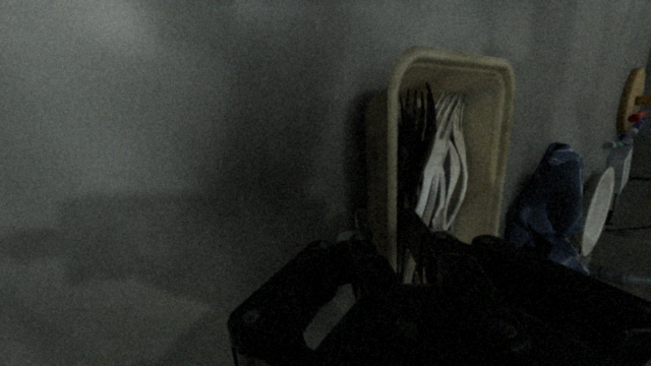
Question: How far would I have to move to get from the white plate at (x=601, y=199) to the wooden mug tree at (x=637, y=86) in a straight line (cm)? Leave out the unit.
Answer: 29.6

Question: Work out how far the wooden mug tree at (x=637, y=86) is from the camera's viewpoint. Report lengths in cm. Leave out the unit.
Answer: 63.1

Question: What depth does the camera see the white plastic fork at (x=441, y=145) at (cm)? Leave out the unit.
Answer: 20.7

